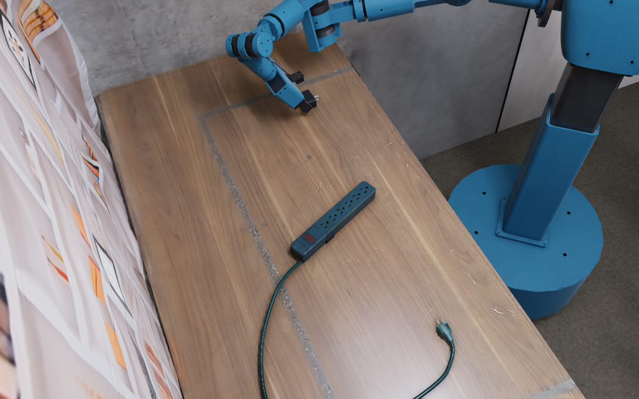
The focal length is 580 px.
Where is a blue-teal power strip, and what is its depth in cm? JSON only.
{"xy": [359, 193], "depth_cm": 142.4}
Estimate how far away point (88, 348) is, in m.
0.554
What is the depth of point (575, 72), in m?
1.474
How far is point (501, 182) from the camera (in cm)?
221.0
